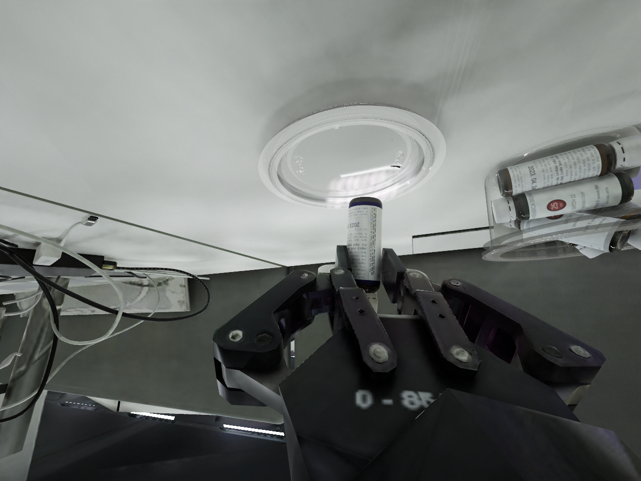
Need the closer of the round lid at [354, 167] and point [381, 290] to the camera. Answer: The round lid at [354, 167]
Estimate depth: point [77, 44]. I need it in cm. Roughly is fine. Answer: 10cm
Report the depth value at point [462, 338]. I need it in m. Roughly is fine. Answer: 0.08m
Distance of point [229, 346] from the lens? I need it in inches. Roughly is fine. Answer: 3in
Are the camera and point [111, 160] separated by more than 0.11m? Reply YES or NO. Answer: YES
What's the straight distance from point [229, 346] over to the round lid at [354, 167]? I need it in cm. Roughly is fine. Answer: 16cm
